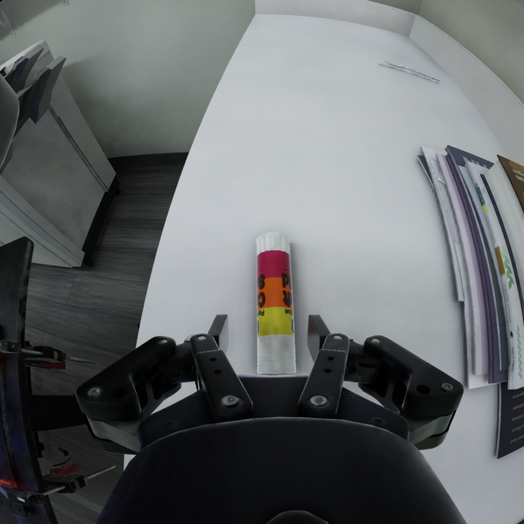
How broad is the paper glue @ (278, 312) in millimetres? 28 millimetres.
What is the distance between the camera and the blue magazine @ (463, 158) in millimetres? 257 millimetres.
Which object has the greater depth, the magazine @ (428, 154) or the lilac magazine @ (477, 310)? The magazine.
Can you tell me whether the purple magazine @ (496, 375) or the thin magazine @ (483, 223) is closer to the camera? The purple magazine.
